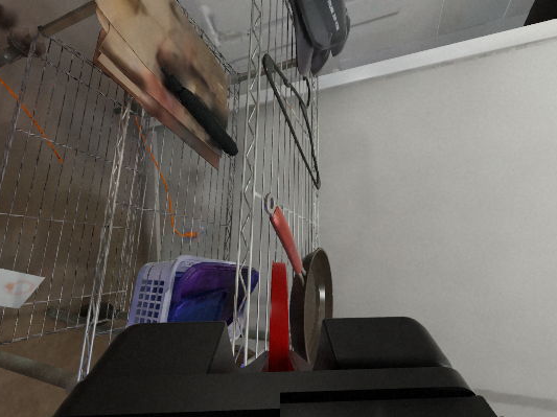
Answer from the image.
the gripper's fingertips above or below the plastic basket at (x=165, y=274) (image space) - below
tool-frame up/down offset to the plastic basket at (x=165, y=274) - down by 15.0 centimetres
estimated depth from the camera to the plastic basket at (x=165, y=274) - 47.4 centimetres
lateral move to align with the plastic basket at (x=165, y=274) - left by 21.8 centimetres
